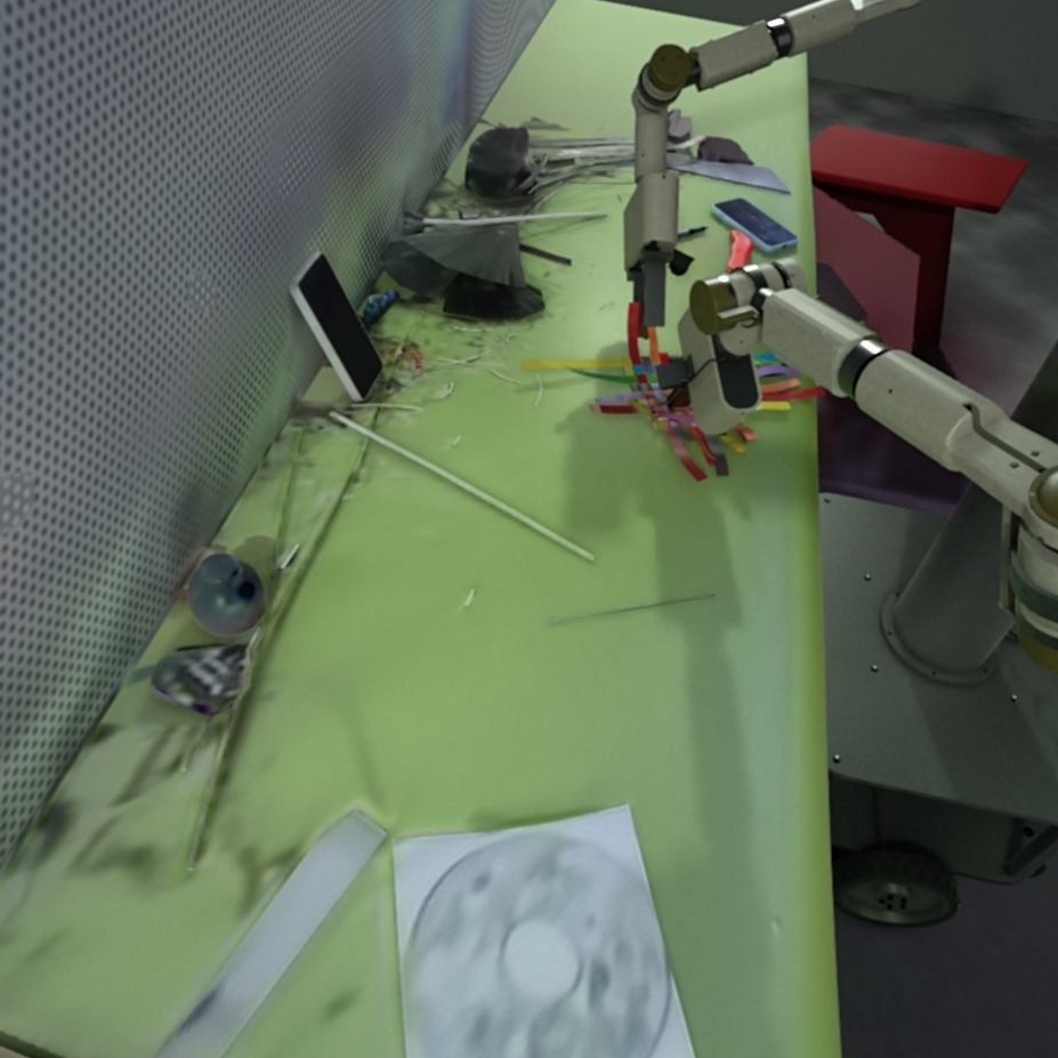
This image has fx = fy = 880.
* **d(the black phone at (312, 277), the blue-grey rounded container at (242, 603)):** 383 mm
* **d(the multicoloured woven mat at (644, 372), the long thin stick at (401, 450)):** 344 mm
* **deeper of the long thin stick at (401, 450) and the multicoloured woven mat at (644, 372):** the multicoloured woven mat
